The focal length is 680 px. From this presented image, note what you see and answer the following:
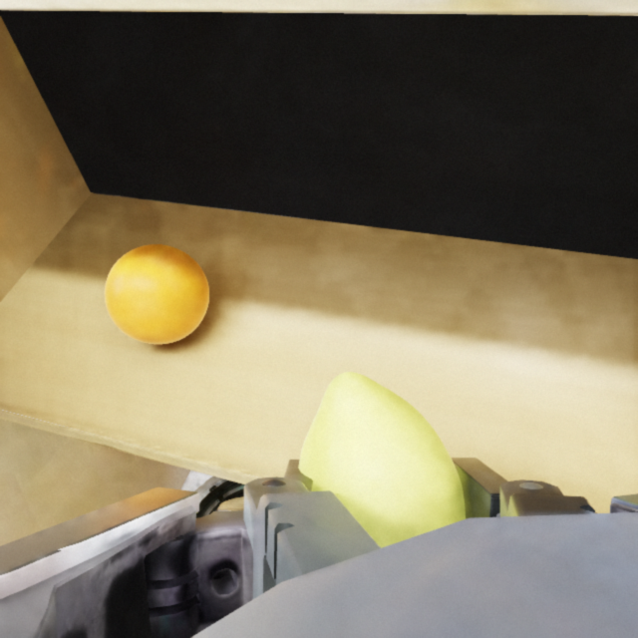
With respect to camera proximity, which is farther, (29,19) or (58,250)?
(58,250)

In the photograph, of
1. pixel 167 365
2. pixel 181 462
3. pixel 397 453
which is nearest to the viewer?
pixel 397 453

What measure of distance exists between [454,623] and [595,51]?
0.237m

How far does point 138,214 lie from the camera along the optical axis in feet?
1.158

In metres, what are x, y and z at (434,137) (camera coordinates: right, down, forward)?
(0.046, -0.072, 0.269)

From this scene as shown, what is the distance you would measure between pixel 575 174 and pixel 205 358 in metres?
0.163

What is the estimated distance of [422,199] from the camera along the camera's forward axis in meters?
0.295

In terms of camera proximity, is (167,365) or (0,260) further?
(0,260)

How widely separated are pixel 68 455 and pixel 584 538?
15.65 inches

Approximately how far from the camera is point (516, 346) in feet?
0.855

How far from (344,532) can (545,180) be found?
0.724 feet

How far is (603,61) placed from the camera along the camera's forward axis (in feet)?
0.735

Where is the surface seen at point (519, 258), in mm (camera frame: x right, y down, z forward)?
(86, -26, 290)

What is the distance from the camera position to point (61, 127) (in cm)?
33.9

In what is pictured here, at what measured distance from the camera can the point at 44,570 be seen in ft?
0.286

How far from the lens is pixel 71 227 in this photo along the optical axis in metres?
0.355

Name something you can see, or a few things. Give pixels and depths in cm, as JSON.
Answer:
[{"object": "orange ball", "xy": [176, 295], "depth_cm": 26.2}]

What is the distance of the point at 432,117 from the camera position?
26.2 cm
